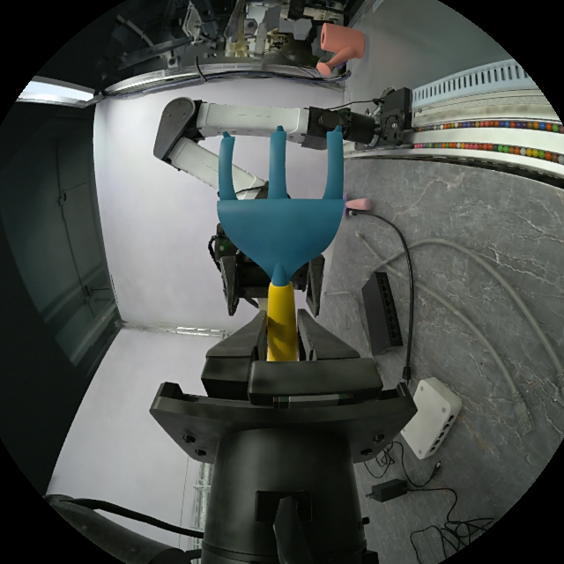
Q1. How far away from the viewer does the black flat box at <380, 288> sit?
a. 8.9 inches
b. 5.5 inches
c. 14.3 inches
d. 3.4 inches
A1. c

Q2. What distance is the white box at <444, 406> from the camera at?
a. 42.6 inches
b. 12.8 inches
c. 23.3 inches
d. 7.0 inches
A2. d

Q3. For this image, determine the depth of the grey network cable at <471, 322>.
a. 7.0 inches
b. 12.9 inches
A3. a

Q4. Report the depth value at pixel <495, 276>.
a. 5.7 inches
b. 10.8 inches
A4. a

